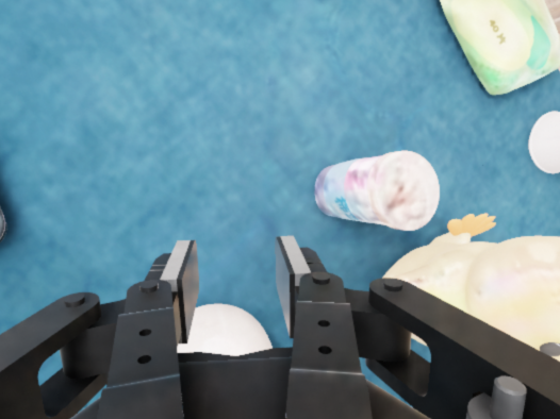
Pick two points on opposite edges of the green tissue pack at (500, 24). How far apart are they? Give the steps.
Actual span ≈ 9.9 cm
Opposite edges: (461, 45), (545, 1)
Span in the image = sqrt((545 - 461)^2 + (45 - 1)^2) = 95 px
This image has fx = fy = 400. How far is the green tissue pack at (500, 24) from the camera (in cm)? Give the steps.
Distance from the camera = focal length * actual span / span in the image = 400 * 9.9 / 95 = 41.7 cm
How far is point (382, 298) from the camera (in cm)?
10.3
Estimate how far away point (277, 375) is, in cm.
7.7
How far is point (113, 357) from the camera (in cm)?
7.4
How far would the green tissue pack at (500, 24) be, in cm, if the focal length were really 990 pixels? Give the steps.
Distance from the camera = focal length * actual span / span in the image = 990 * 9.9 / 95 = 103.2 cm
